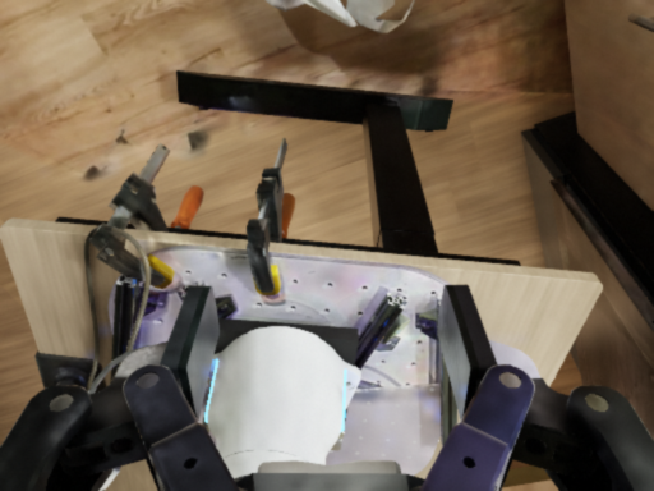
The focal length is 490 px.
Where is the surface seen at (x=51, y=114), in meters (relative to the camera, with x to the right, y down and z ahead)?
(-0.738, -0.351, 1.323)

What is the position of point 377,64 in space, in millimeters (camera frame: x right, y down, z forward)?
(125, -448, 1224)

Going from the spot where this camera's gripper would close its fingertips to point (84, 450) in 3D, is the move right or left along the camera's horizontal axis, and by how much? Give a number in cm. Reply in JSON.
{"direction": "left", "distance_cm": 5.9}

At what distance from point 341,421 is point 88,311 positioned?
1.116 feet

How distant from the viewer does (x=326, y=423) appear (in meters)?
0.504

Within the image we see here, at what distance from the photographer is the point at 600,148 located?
3.470ft

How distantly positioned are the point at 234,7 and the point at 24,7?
0.498 metres

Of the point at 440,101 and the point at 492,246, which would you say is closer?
the point at 440,101

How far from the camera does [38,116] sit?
1328 millimetres

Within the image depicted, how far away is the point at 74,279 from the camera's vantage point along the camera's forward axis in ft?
1.912

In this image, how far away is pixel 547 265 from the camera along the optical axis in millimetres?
1516

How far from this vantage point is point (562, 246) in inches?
45.46

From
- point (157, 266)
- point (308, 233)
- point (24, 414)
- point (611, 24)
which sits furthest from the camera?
point (308, 233)

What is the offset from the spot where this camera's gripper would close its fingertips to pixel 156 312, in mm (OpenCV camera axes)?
(-208, 66, 426)

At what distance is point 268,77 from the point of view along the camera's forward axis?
4.099ft

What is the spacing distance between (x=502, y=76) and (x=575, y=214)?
1.473 feet

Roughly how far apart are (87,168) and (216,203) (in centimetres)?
37.5

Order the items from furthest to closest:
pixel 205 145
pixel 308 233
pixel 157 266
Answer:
pixel 308 233
pixel 205 145
pixel 157 266

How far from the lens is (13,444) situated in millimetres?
106

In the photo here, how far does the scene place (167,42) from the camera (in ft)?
3.959

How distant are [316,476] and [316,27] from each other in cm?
121.5

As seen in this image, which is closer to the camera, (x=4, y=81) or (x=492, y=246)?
(x=4, y=81)

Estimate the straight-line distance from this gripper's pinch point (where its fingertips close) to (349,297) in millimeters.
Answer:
408

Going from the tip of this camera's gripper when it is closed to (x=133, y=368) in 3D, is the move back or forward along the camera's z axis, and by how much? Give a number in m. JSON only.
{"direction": "back", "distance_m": 0.042}

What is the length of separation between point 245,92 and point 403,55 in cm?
39.6

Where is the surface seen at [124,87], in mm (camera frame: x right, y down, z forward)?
(-523, -408, 1275)

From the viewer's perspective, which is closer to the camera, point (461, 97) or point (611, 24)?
point (611, 24)
